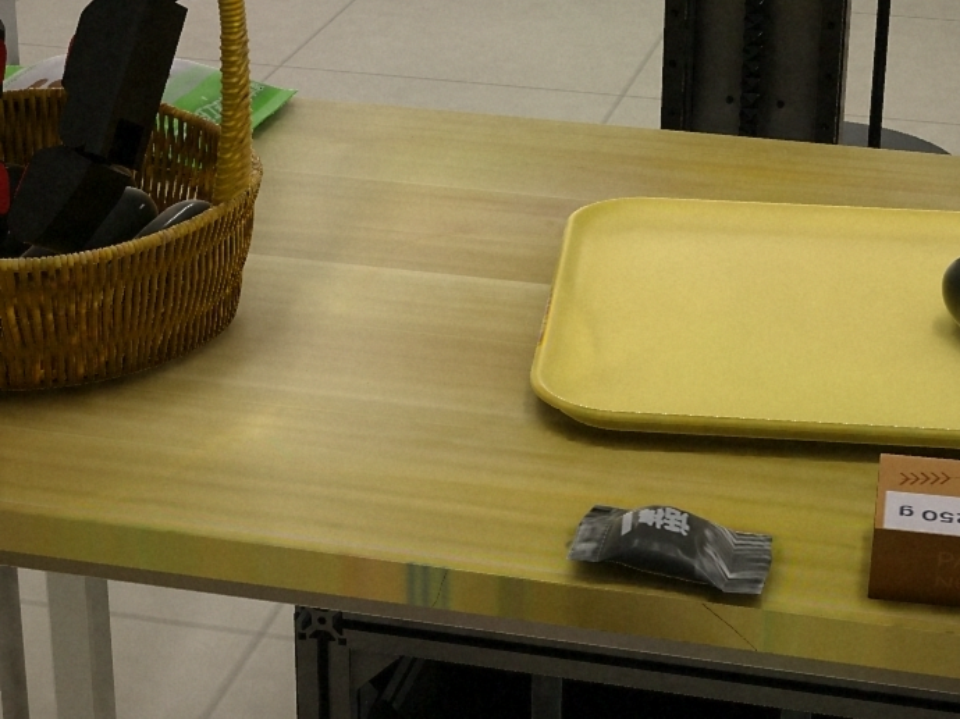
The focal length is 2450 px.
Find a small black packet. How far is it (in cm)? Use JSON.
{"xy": [654, 527], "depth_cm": 108.6}
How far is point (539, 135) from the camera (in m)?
1.632
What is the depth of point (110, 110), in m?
1.237
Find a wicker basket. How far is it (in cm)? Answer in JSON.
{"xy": [56, 314], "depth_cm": 122.4}
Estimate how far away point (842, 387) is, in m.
1.263
